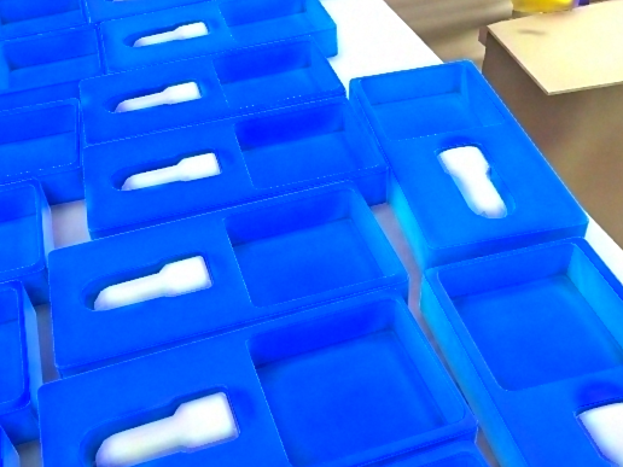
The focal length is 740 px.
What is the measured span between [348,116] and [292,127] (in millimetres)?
34

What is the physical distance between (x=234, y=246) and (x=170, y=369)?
0.101 m

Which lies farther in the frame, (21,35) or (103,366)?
(21,35)

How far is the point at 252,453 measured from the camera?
0.276 m

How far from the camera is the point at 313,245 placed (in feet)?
1.279

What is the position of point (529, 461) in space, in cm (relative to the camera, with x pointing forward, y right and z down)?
(27.0, 7.7, 8.2)

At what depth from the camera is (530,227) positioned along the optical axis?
0.362m

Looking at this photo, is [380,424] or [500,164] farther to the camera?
[500,164]

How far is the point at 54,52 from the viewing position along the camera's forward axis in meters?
0.549

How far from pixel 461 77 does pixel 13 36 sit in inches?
12.80

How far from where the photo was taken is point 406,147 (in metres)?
0.415

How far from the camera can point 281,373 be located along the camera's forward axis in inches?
12.94

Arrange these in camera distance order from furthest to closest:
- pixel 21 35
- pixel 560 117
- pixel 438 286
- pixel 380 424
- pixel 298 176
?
1. pixel 560 117
2. pixel 21 35
3. pixel 298 176
4. pixel 438 286
5. pixel 380 424

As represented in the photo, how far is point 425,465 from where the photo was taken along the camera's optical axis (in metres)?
0.270

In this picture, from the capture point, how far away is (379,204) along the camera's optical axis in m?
0.415

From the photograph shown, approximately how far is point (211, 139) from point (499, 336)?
195 millimetres

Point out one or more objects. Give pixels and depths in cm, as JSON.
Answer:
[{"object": "blue tray", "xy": [272, 11], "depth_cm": 58.2}]

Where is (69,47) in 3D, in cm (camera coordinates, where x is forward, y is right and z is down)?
(55.0, -18.1, -13.9)
